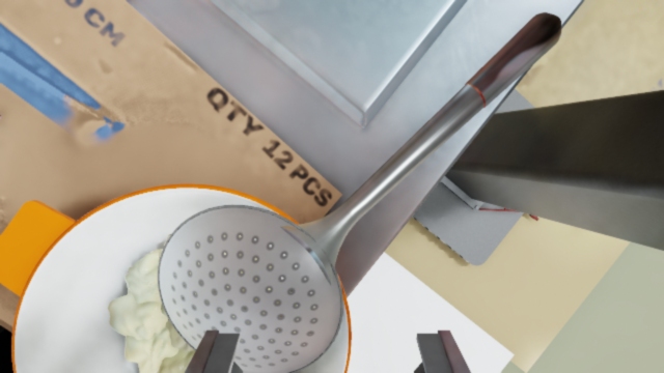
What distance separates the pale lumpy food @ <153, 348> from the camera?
311 millimeters
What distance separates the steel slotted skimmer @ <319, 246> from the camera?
267 millimeters
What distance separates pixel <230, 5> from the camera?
317 millimeters
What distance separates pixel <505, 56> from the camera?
329 millimeters
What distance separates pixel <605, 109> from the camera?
634 millimeters
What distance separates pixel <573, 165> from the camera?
609 millimeters
